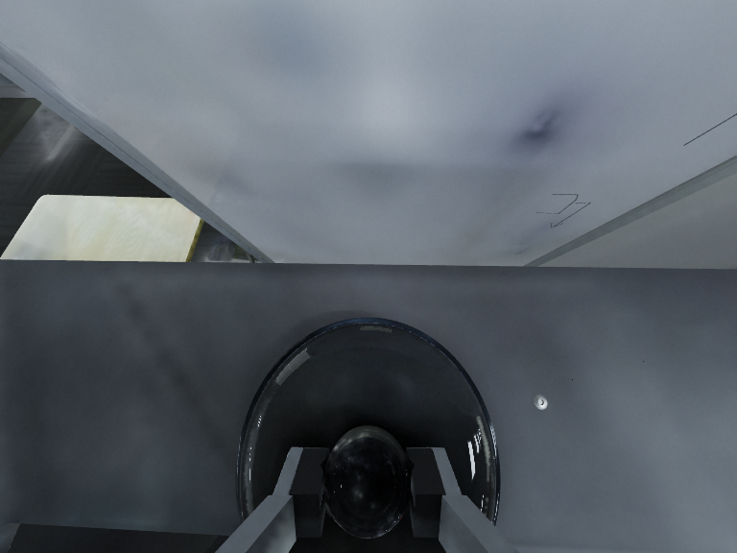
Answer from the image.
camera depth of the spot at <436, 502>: 7 centimetres
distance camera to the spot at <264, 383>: 11 centimetres
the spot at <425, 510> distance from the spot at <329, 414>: 5 centimetres
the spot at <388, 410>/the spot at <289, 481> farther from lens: the spot at <388, 410>
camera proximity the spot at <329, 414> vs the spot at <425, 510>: the spot at <425, 510>
